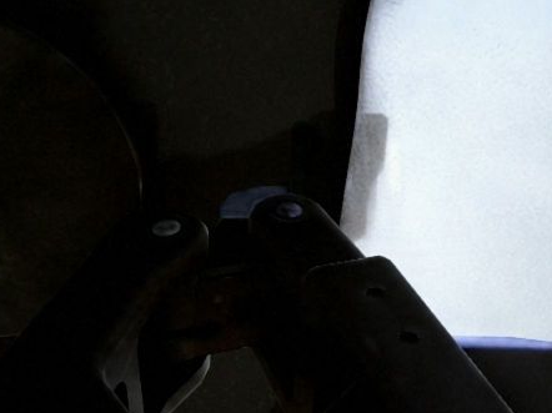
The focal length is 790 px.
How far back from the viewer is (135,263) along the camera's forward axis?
0.110 meters

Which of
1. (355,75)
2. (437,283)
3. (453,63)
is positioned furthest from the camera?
(437,283)

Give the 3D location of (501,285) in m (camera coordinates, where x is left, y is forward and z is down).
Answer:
(-0.076, 0.266, 0.027)

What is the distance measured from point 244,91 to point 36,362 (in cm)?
16.7

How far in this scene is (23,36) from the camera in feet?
0.726

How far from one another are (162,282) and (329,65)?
0.485ft

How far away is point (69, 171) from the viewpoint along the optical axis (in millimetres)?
243

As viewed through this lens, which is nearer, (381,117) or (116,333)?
(116,333)

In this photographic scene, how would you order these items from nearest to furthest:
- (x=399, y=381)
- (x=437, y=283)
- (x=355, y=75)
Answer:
(x=399, y=381), (x=355, y=75), (x=437, y=283)

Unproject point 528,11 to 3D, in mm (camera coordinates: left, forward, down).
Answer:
(-70, 215, -54)

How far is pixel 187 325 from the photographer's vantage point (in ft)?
0.394

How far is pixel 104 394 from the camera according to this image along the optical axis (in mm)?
87

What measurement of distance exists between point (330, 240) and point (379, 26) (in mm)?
120

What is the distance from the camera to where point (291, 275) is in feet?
0.357

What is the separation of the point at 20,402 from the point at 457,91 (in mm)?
172

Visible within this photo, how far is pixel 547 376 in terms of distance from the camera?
93 millimetres

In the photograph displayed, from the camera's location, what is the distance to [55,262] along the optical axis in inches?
10.27

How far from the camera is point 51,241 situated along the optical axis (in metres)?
0.257

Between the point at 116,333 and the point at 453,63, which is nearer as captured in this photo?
the point at 116,333

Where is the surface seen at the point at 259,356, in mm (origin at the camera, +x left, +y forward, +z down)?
(3, 129, 24)

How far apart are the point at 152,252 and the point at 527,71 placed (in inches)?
6.01

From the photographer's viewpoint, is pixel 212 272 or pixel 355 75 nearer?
pixel 212 272
